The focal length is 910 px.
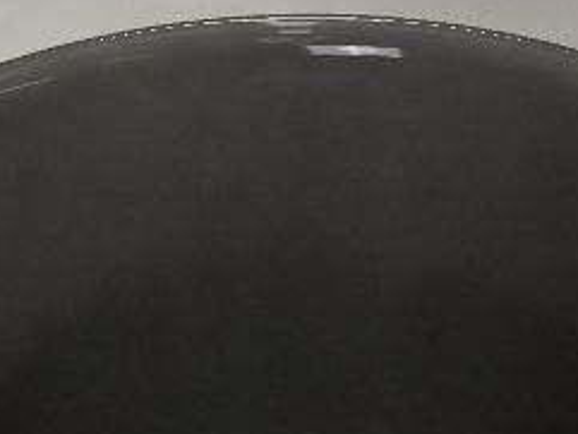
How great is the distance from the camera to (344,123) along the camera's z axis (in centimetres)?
10.5

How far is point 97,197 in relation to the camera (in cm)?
10.1

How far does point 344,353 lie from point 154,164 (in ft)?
0.122

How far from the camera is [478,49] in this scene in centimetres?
9.7

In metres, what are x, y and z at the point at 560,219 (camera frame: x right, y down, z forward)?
(0.029, 0.000, 0.098)

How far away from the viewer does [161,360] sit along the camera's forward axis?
0.381 feet

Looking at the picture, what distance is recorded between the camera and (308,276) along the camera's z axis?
0.380ft

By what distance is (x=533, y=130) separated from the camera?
0.096 meters

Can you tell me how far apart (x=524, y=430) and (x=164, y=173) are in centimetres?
5.3

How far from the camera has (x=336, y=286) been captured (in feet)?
0.381

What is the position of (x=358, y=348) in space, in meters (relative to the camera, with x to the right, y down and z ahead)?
(0.009, 0.017, 0.120)

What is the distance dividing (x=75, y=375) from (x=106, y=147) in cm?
2.8

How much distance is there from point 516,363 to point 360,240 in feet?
0.077

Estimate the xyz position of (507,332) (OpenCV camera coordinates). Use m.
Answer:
(0.026, 0.013, 0.109)

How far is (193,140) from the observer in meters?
0.104

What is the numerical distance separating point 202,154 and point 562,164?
0.131ft

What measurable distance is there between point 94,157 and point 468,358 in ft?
0.169

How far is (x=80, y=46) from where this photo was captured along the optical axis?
0.311 feet
